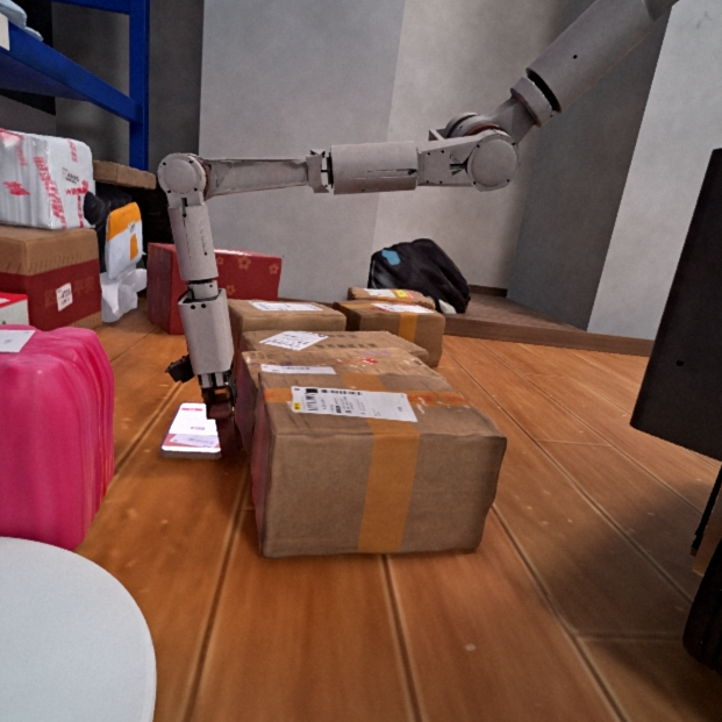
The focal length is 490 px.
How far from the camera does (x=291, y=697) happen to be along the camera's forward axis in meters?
0.34

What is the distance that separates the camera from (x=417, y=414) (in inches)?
20.08

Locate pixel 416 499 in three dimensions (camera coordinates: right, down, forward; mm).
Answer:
(54, 134, 477)

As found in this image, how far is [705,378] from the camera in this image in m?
0.33

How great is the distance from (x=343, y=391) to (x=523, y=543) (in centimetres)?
26.0

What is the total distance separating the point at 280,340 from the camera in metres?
0.84

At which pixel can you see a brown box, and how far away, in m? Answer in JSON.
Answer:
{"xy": [329, 440], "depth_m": 0.439}

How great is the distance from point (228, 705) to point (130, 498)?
0.894ft

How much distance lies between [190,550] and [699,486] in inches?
28.65

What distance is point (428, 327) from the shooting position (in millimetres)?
1149

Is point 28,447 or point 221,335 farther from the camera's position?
point 221,335

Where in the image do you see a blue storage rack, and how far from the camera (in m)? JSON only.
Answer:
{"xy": [36, 64], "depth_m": 0.930}

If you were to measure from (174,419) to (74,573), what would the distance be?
0.35 meters

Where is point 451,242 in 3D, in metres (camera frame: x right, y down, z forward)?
(0.412, -0.539, 2.246)

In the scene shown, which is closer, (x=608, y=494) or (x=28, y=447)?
(x=28, y=447)

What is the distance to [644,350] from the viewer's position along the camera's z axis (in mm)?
1675

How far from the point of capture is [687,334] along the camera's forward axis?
331 mm

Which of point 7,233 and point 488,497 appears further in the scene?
point 7,233

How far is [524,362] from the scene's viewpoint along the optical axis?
4.516 ft
